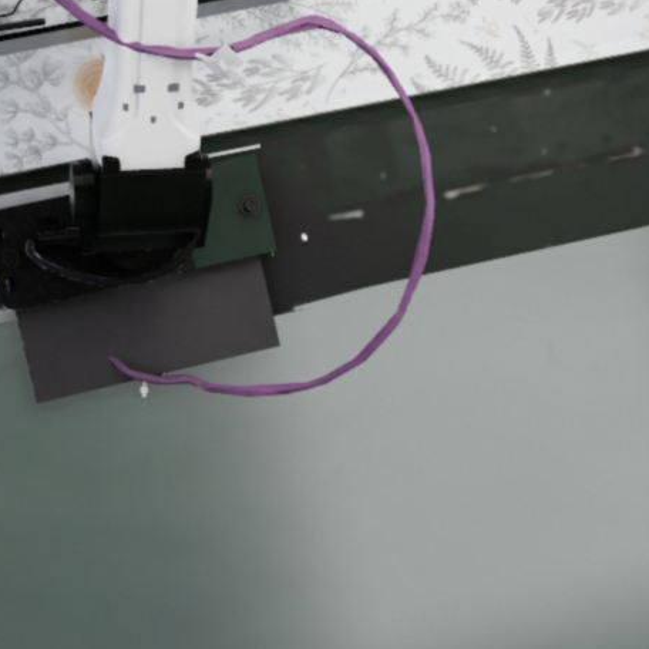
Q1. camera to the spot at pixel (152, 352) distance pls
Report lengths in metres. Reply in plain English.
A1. The z-distance from the camera to the spot at pixel (152, 352) is 1.13 m.

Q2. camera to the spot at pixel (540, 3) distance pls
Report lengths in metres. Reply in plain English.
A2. The z-distance from the camera to the spot at pixel (540, 3) is 1.22 m.

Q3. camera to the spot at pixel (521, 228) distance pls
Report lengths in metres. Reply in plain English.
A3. The z-distance from the camera to the spot at pixel (521, 228) is 1.21 m.

